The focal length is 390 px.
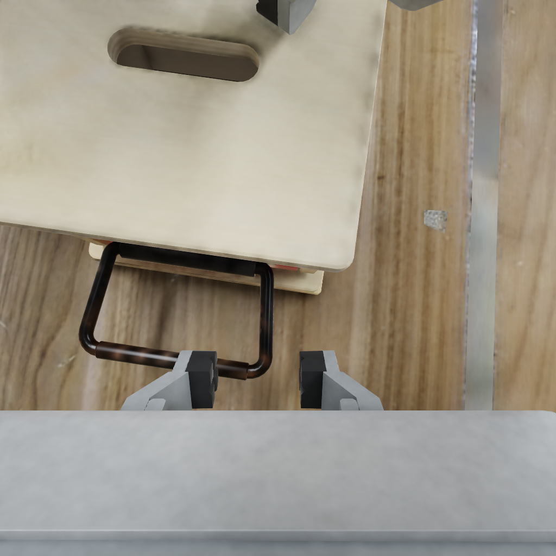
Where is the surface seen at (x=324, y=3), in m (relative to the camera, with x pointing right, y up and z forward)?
(0.018, 0.107, 0.152)

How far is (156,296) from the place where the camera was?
26.7cm

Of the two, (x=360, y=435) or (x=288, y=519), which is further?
(x=360, y=435)

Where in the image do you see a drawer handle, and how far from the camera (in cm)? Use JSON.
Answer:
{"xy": [147, 355], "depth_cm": 19.5}

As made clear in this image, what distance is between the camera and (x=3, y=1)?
5.94 inches

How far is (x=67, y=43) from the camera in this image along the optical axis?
150mm

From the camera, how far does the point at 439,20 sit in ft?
0.94

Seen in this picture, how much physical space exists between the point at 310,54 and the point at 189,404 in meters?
0.14

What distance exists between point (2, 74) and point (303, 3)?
4.56 inches

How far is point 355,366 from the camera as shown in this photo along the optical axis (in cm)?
26.2

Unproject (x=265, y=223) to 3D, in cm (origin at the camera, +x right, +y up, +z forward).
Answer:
(-0.5, 2.0, 14.4)

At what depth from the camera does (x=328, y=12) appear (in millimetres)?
152

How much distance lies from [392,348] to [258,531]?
0.20m

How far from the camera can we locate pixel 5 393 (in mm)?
262

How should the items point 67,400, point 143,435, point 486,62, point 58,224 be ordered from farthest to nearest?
1. point 486,62
2. point 67,400
3. point 58,224
4. point 143,435

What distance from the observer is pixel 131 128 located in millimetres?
147

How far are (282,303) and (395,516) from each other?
18.6cm

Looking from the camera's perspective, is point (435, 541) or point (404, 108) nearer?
point (435, 541)
